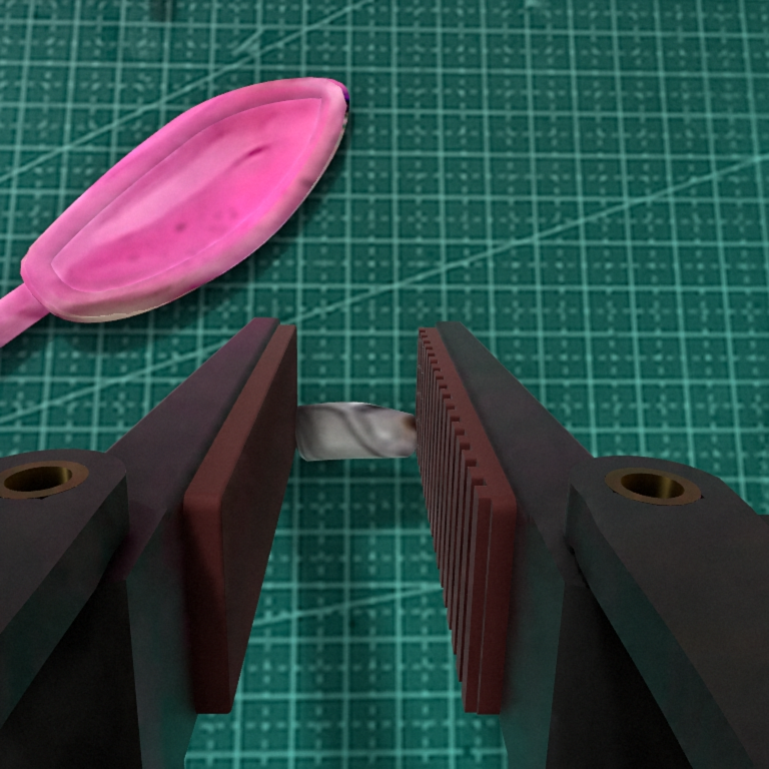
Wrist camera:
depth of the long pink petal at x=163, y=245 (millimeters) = 144
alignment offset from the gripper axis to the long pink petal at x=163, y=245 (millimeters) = 38 to the left, then 22 up
